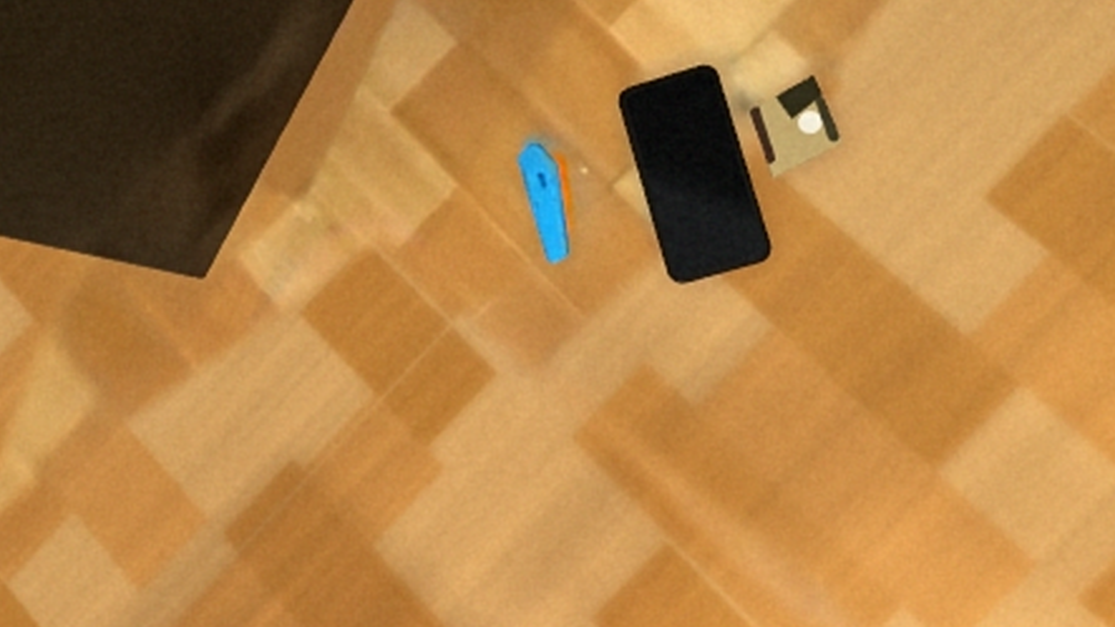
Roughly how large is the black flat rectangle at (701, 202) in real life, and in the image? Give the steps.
Real span: about 15.3 cm
Edge pixels: (664, 75), (723, 274)
Span in pixels = sqrt((723 - 664)^2 + (274 - 75)^2) = 208 px
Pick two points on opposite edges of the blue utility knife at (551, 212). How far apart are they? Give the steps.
Real span: about 8.9 cm
Edge pixels: (531, 143), (565, 256)
Span in pixels = sqrt((565 - 531)^2 + (256 - 143)^2) = 118 px
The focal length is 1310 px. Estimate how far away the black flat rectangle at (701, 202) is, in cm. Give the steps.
Distance = focal length * real span / span in pixels = 1310 * 15.3 / 208 = 96.4 cm
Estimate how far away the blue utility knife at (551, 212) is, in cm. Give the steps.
Distance = focal length * real span / span in pixels = 1310 * 8.9 / 118 = 98.8 cm
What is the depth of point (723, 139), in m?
0.952
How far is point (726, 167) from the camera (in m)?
0.949
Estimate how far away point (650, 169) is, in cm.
96.3
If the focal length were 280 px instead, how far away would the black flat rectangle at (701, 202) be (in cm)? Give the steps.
Distance = focal length * real span / span in pixels = 280 * 15.3 / 208 = 20.6 cm
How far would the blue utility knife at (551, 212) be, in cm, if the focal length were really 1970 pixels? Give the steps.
Distance = focal length * real span / span in pixels = 1970 * 8.9 / 118 = 148.6 cm
